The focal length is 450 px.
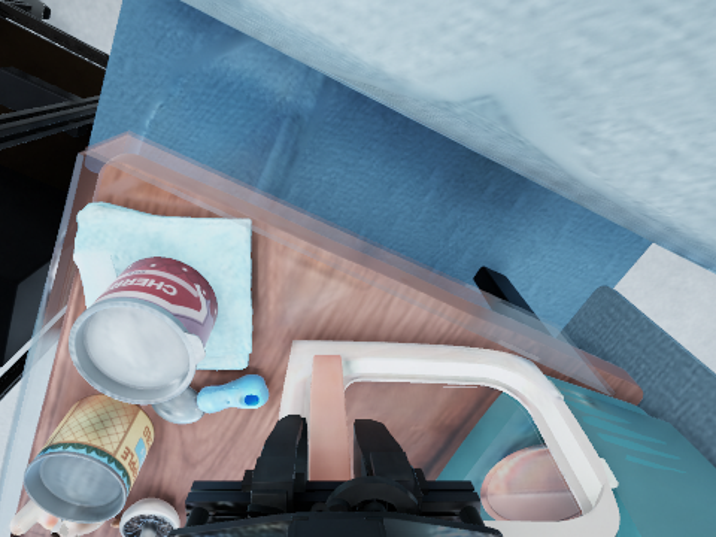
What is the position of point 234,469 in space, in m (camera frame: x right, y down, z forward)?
(-0.101, 0.163, 0.357)

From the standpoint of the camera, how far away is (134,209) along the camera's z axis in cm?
25.8

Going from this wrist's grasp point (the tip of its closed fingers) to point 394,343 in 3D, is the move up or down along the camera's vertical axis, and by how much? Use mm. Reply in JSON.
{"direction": "up", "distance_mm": 24}

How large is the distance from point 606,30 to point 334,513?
176mm

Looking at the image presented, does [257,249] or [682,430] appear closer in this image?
[257,249]

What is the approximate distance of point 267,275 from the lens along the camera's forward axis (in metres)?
0.28

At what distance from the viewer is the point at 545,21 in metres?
0.15

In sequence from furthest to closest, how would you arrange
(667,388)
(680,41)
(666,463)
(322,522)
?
1. (667,388)
2. (666,463)
3. (680,41)
4. (322,522)

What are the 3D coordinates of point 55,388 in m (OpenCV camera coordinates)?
(-0.223, 0.089, 0.313)

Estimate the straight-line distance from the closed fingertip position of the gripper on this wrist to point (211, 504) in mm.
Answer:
64

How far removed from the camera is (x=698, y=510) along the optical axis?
23.1 cm

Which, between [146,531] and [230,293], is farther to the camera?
[146,531]

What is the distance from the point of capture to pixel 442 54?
0.557 feet

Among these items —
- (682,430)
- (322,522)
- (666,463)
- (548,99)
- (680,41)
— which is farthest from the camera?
(682,430)

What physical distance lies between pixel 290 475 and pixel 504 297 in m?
0.38

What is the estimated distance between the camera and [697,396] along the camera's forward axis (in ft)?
1.05

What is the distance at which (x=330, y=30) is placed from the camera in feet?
0.56

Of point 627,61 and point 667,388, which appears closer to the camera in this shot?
point 627,61

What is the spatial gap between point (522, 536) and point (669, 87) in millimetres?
177

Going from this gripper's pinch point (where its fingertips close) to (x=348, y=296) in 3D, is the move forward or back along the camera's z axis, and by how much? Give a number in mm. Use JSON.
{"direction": "forward", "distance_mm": 92}

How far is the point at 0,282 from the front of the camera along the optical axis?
21.91 inches

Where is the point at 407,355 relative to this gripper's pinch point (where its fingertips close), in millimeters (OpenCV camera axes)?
(44, -19, 91)

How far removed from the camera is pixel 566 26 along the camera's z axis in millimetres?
154

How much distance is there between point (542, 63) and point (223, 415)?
299 mm

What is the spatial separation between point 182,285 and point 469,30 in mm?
187

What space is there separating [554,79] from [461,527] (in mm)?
155

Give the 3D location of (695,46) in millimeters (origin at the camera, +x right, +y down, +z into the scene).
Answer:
(107, -71, 153)
